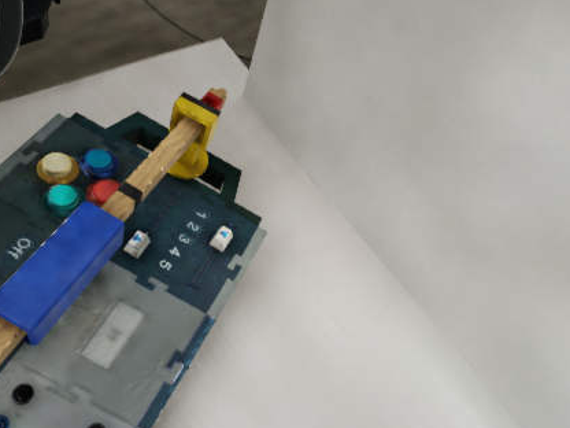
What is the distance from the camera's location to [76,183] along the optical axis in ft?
1.573

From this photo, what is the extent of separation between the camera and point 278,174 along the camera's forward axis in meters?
0.663

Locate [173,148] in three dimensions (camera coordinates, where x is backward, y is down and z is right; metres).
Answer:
(-0.447, -0.054, -0.091)

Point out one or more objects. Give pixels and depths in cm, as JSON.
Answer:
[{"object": "blue rectangular sleeve", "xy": [80, 242], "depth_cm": 37.6}, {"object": "yellow support", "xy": [199, 163], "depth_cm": 52.1}]

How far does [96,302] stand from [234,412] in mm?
171

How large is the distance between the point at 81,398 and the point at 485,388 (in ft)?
1.413

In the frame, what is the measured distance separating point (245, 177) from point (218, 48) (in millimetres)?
212

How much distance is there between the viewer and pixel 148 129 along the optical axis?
1.740 ft

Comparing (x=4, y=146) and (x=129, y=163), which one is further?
(x=4, y=146)

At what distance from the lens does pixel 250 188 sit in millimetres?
640

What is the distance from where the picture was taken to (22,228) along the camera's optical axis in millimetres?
446

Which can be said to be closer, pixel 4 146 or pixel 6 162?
pixel 6 162

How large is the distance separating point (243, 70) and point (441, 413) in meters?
0.498

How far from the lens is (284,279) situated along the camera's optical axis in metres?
0.592

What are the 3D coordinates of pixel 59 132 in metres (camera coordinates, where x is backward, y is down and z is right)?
(-0.500, -0.074, -0.204)

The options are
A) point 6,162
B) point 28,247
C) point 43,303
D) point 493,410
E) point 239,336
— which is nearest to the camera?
point 43,303

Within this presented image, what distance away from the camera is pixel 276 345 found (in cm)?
55.1

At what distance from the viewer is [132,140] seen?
0.539m
